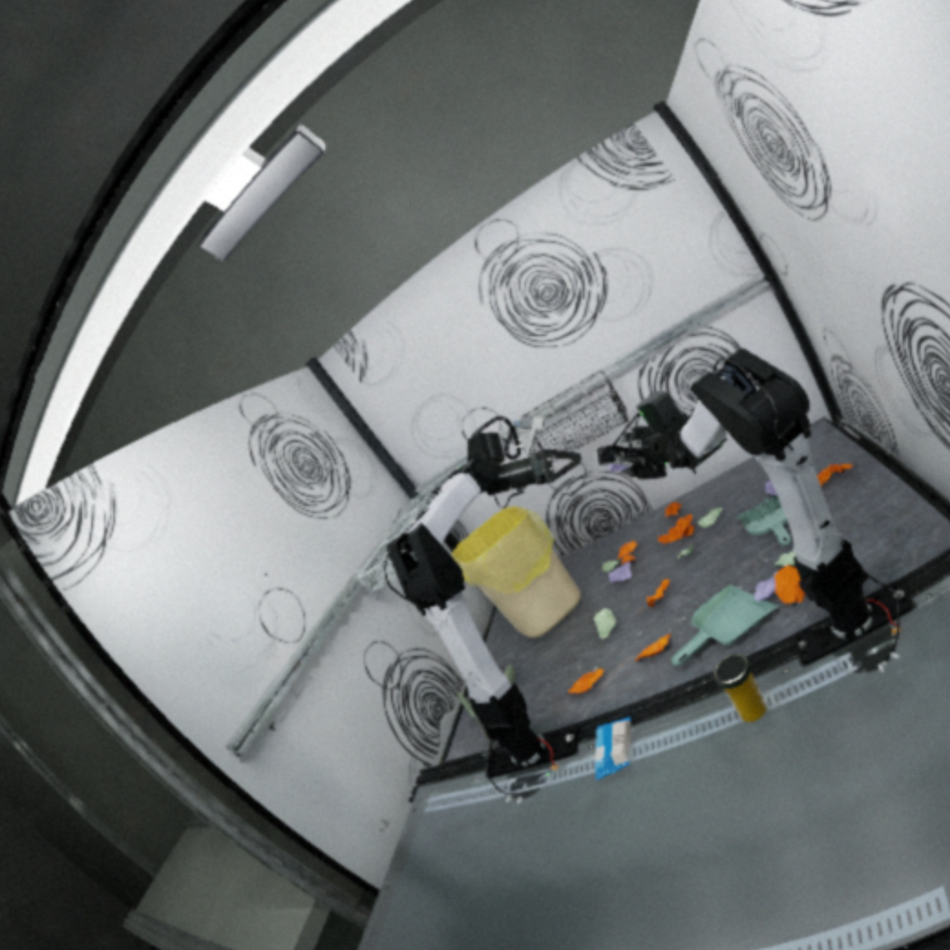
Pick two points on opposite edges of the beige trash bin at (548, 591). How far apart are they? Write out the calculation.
Actual size ≈ 18.5 cm
Edge pixels: (504, 614), (567, 571)
Size in the image = √((567 − 504)² + (614 − 571)²) = 76 px
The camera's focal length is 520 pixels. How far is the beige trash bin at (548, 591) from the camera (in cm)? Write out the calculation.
Distance = focal length × actual size ÷ size in the image = 520 × 18.5 ÷ 76 = 126.6 cm
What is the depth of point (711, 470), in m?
1.408
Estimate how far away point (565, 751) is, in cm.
84.2
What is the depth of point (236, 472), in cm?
102.9
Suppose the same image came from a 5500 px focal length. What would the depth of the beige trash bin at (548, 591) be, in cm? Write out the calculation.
Distance = focal length × actual size ÷ size in the image = 5500 × 18.5 ÷ 76 = 1338.8 cm
